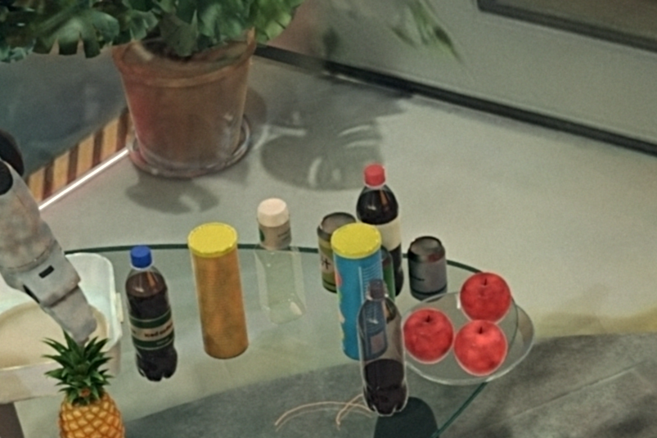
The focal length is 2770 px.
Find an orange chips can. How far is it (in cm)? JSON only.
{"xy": [209, 282], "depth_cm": 400.1}
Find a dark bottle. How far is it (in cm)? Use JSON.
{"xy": [140, 312], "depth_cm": 397.2}
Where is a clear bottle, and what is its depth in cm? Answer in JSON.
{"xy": [390, 348], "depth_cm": 387.1}
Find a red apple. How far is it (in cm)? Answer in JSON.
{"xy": [484, 295], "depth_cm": 403.4}
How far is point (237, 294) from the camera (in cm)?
403.1
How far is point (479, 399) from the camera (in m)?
4.579
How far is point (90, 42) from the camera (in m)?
4.444
